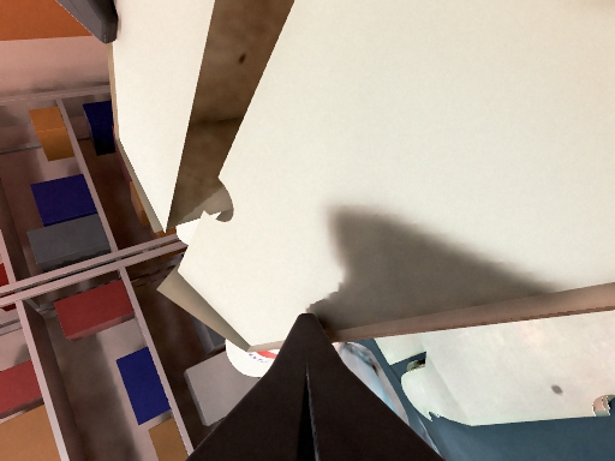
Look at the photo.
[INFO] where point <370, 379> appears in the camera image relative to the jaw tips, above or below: Below.
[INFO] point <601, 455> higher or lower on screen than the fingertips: Lower.
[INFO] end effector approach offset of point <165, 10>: 1.4 cm.
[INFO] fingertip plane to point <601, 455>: 2.6 cm.
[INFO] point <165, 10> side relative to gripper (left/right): Left.
